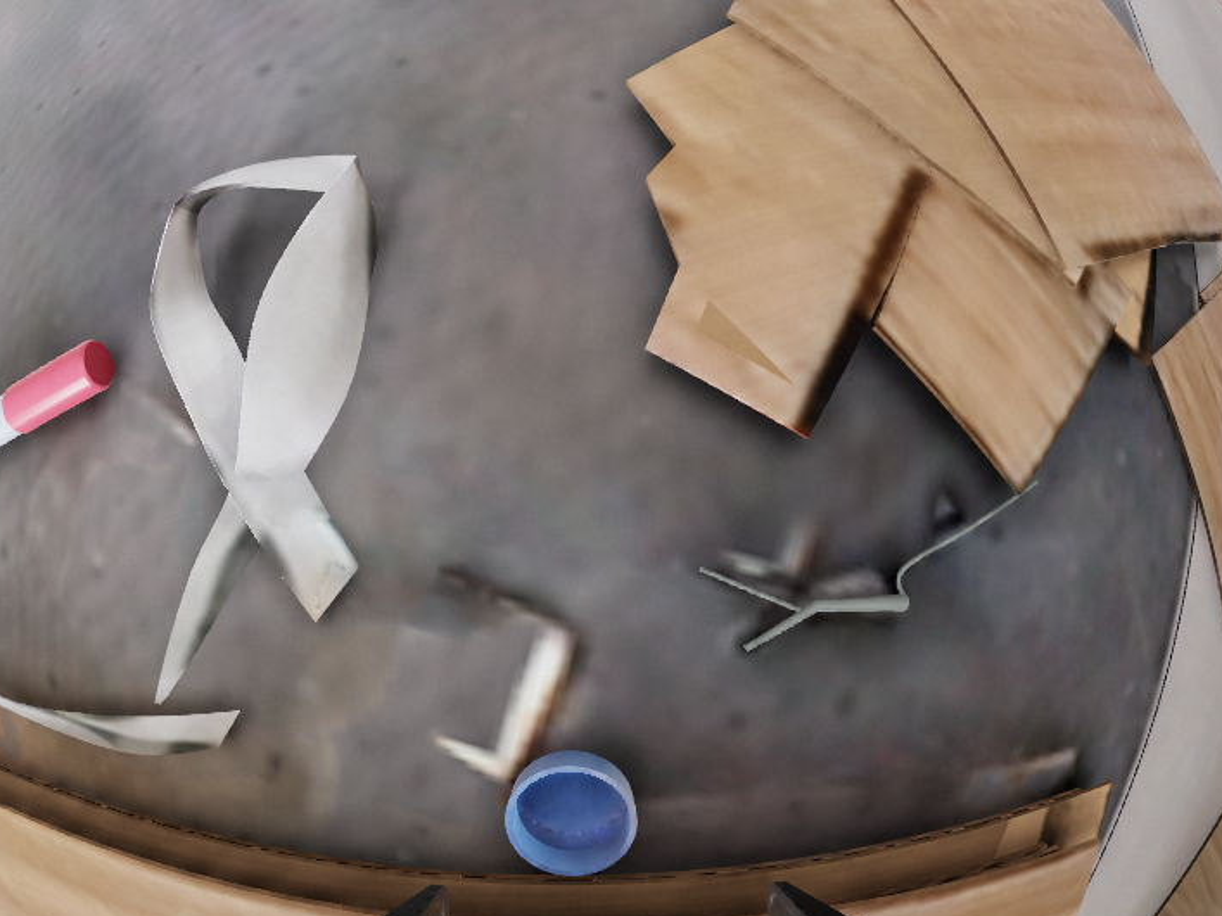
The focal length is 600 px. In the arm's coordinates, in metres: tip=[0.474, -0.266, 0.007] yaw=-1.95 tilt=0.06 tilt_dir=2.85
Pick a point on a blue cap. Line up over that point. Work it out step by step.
Blue cap: pixel (557, 823)
Where the gripper would land: (602, 767)
Offset right in the image ≈ -0.011 m
Offset up in the image ≈ -0.016 m
Image right, in the arm's axes = (cos(yaw), sin(yaw)) = (cos(-1.95), sin(-1.95)) = (-0.370, -0.929)
Image up, in the arm's axes = (-sin(yaw), cos(yaw)) = (0.929, -0.370)
Move = offset right × image right + offset up × image up = -0.011 × (-0.370, -0.929) + (-0.016) × (0.929, -0.370) = (-0.011, 0.016) m
Goal = tip + move = (0.474, -0.266) + (-0.011, 0.016) = (0.463, -0.250) m
Length of the move = √((-0.011)² + 0.016²) = 0.019 m
Already lined up (within 0.02 m)? 0.019 < 0.02, so yes
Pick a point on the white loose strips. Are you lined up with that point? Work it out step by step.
White loose strips: pixel (237, 401)
Where the gripper would land: (602, 767)
Offset right in the image ≈ -0.093 m
Offset up in the image ≈ 0.089 m
Image right, in the arm's axes = (cos(yaw), sin(yaw)) = (cos(-1.95), sin(-1.95)) = (-0.370, -0.929)
Image up, in the arm's axes = (-sin(yaw), cos(yaw)) = (0.929, -0.370)
Move = offset right × image right + offset up × image up = -0.093 × (-0.370, -0.929) + 0.089 × (0.929, -0.370) = (0.117, 0.053) m
Goal = tip + move = (0.474, -0.266) + (0.117, 0.053) = (0.591, -0.213) m
Length of the move = √(0.117² + 0.053²) = 0.128 m
Lined up (within 0.02 m)? 0.128 ≥ 0.02, so no
